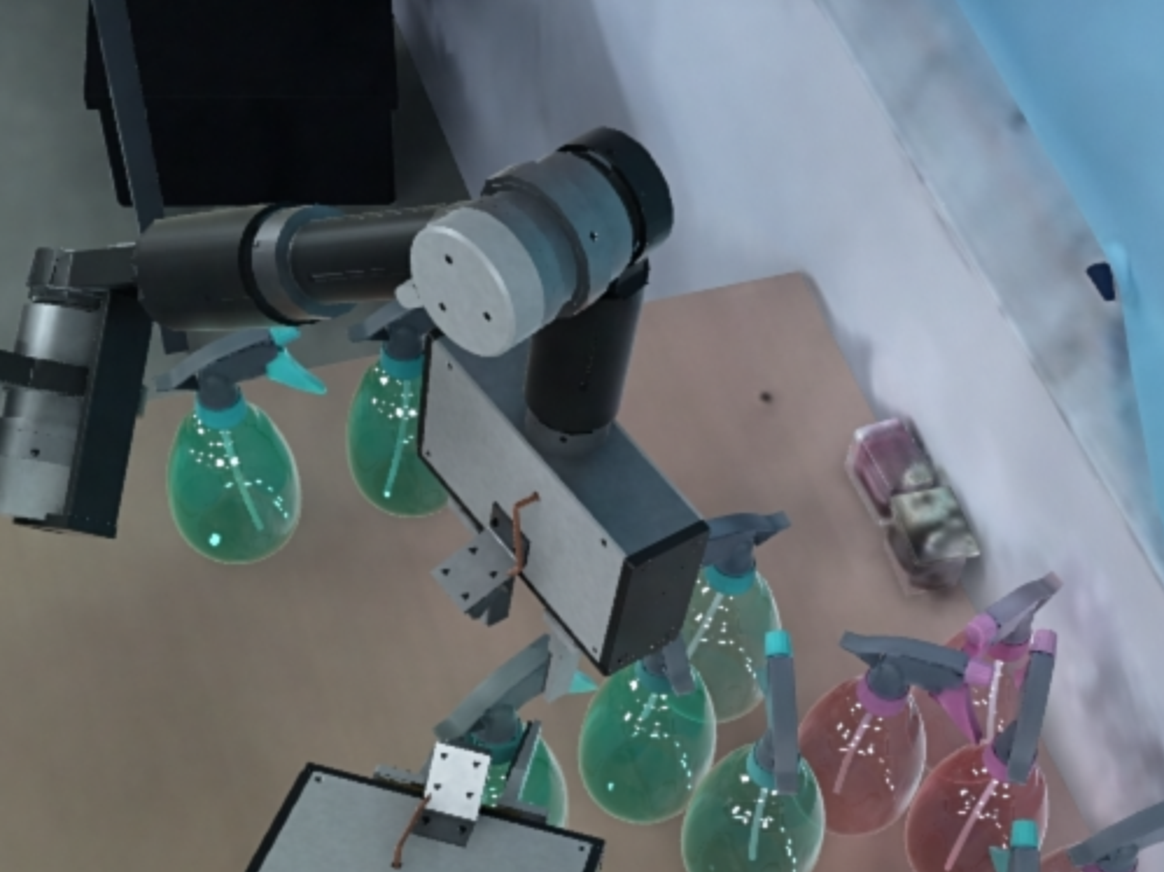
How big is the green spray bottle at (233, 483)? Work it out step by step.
Physical span ≈ 8.2 cm
Edge pixels: (168, 492), (298, 476)
Apparent span = √((298 − 168)² + (492 − 476)²) = 131 px
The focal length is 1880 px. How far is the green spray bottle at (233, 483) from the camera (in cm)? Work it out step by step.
Distance from the camera = focal length × physical span ÷ apparent span = 1880 × 8.2 ÷ 131 = 117.7 cm
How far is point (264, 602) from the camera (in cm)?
125.9
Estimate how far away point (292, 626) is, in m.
1.253
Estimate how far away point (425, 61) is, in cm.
256.3
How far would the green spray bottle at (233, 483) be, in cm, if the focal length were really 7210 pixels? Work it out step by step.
Distance from the camera = focal length × physical span ÷ apparent span = 7210 × 8.2 ÷ 131 = 451.3 cm
